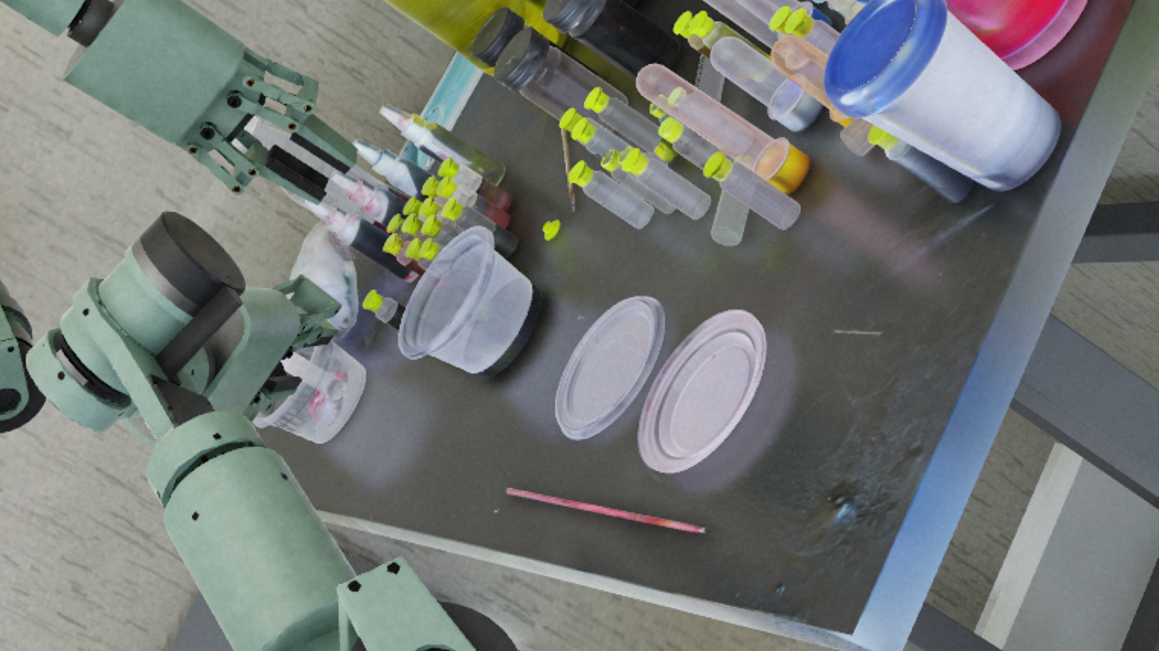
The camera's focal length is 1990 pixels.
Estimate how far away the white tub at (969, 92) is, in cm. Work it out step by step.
Real span ~ 5.6 cm
Edge pixels: (937, 160), (1011, 68)
Span in the image = sqrt((1011 - 937)**2 + (160 - 68)**2) = 118 px
Distance from the camera = focal length * real span / span in the image = 1990 * 5.6 / 118 = 94.4 cm
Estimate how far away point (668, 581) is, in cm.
104.5
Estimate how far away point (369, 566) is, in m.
1.878
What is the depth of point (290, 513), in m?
0.879
